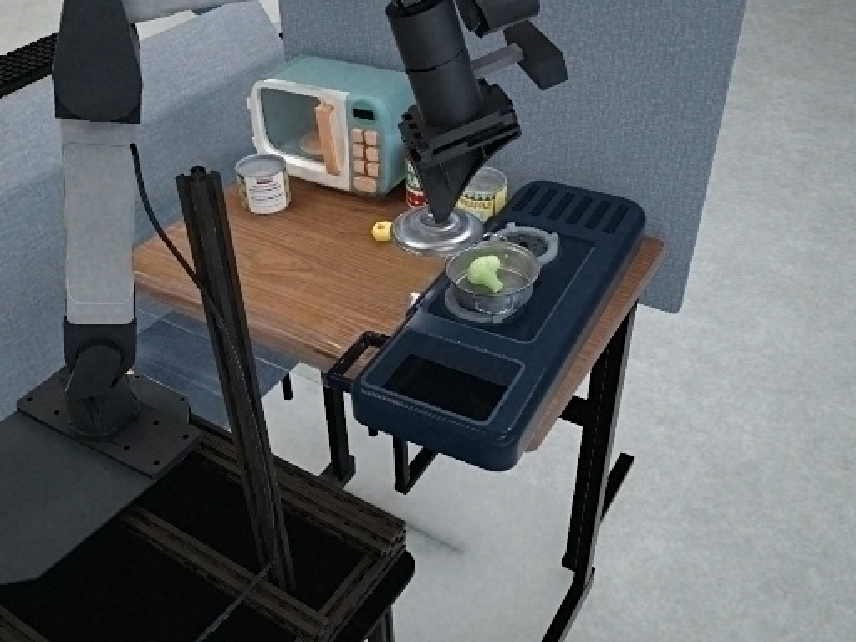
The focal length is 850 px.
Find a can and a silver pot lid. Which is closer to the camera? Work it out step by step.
Can: at (278, 196), depth ≈ 112.3 cm
Silver pot lid: at (405, 234), depth ≈ 82.2 cm
Depths: 82.2 < 112.3
Answer: silver pot lid
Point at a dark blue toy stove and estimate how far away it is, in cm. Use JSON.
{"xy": [489, 423], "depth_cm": 75.8}
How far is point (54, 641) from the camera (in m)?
0.743
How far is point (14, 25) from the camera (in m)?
1.815
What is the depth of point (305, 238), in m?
1.083
